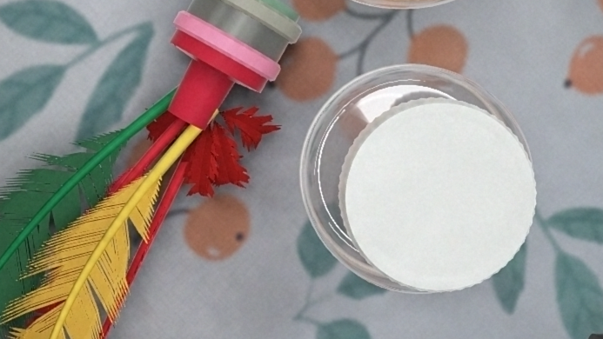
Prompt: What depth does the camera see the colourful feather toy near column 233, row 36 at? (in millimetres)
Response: 306

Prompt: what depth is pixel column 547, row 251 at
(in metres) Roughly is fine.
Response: 0.35

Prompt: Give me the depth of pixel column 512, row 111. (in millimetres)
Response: 346

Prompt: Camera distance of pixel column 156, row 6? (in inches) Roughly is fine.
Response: 13

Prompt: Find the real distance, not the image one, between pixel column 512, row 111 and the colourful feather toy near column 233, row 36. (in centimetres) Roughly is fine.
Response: 10

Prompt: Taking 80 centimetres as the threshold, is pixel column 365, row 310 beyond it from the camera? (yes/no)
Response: no

